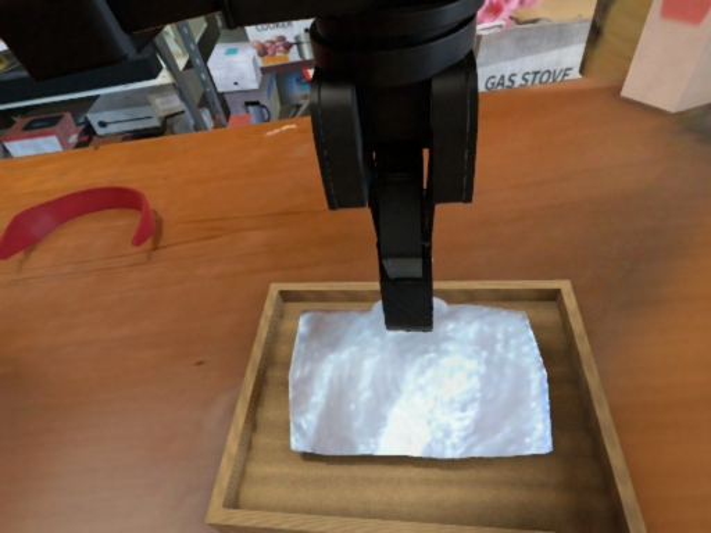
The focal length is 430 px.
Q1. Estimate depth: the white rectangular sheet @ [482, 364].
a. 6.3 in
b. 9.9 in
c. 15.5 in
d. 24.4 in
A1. b

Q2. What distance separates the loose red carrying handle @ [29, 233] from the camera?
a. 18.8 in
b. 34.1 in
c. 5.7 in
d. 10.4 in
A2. a

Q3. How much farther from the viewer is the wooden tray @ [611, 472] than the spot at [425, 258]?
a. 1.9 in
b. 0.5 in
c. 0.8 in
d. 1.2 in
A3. a

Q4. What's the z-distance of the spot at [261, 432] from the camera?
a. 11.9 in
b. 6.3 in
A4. a

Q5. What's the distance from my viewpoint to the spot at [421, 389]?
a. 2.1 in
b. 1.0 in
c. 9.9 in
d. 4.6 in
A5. c

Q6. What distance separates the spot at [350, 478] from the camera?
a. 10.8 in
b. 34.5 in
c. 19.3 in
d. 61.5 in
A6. a

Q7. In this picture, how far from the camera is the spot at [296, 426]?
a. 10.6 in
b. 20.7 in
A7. a

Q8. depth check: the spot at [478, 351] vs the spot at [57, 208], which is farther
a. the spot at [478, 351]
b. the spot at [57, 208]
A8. b

